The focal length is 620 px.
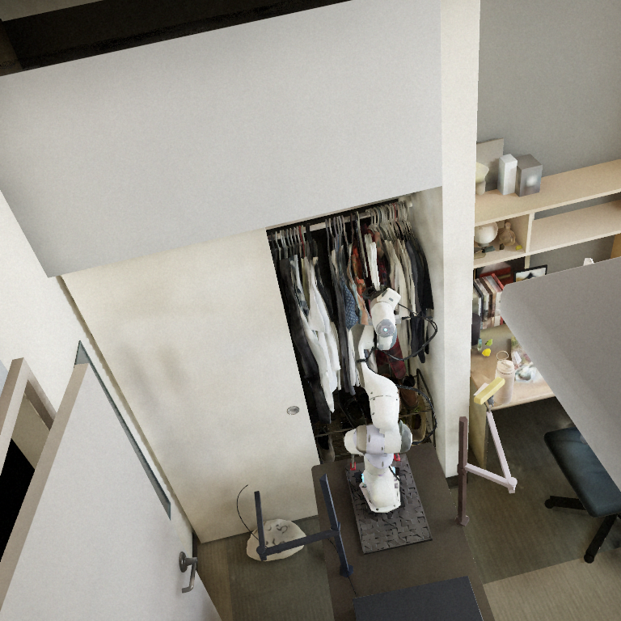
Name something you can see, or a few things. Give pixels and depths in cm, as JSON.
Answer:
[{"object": "orange patterned shirt", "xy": [359, 282], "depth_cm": 289.5}, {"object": "cream water bottle", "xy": [506, 367], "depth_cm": 297.6}]

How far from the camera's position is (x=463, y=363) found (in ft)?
9.834

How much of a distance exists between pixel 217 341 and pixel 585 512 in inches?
90.49

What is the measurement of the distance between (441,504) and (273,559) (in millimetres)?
1153

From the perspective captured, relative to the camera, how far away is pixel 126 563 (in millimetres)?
1980

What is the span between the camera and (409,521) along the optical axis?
273.4cm

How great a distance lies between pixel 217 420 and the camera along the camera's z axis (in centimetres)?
297.8

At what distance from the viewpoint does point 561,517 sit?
342.5cm

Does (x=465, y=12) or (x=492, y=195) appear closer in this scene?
(x=465, y=12)

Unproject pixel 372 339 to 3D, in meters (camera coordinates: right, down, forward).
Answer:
(0.239, 0.111, 2.375)

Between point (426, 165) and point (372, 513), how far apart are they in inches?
60.21

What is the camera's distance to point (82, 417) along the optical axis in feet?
5.867

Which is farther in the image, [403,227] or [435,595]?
[403,227]

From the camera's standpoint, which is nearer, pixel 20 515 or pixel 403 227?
pixel 20 515

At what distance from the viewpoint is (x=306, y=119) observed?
206.8cm

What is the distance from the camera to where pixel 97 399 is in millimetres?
1906

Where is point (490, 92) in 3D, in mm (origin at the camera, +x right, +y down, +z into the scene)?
(851, -1030, 2909)

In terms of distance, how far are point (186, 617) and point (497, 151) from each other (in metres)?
2.571
